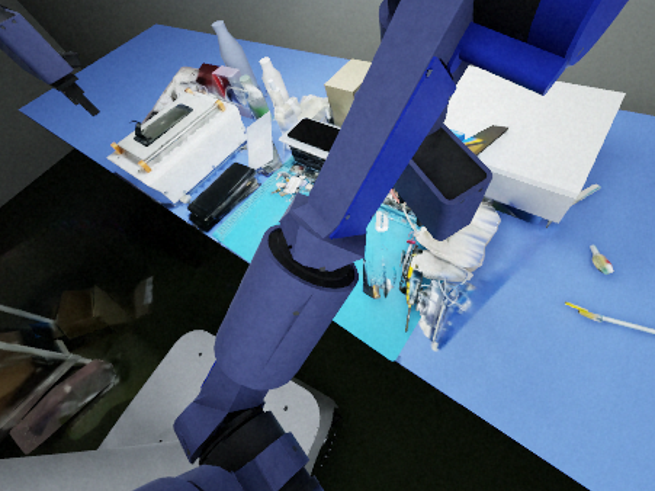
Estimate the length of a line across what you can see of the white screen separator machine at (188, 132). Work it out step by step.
Real span ≈ 24.2 cm
Opposite edges: (137, 178), (224, 101)
Apparent span = √((224 - 137)² + (178 - 101)²) = 116 px
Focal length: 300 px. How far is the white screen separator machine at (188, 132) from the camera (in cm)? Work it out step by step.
Distance = focal length · real span / apparent span = 300 · 24.2 / 116 = 62.6 cm
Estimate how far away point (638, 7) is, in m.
0.645
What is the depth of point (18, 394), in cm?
110.2
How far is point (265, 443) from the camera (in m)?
0.222
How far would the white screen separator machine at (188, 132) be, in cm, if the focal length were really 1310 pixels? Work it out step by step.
Distance = focal length · real span / apparent span = 1310 · 24.2 / 116 = 273.3 cm
